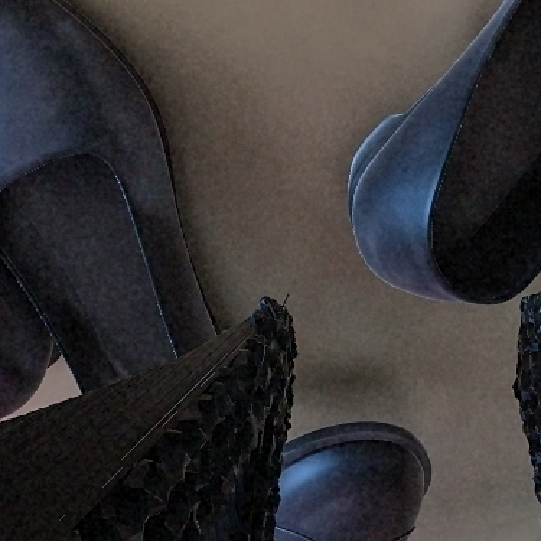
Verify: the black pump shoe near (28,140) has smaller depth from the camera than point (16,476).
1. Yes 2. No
2. No
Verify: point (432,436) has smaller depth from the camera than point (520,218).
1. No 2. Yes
1. No
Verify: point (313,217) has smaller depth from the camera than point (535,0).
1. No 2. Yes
1. No
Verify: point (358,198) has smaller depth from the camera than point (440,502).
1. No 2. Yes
2. Yes
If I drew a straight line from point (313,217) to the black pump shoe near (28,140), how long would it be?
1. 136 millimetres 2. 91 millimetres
1. 136 millimetres
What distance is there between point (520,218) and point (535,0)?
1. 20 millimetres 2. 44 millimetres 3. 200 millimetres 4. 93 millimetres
4. 93 millimetres
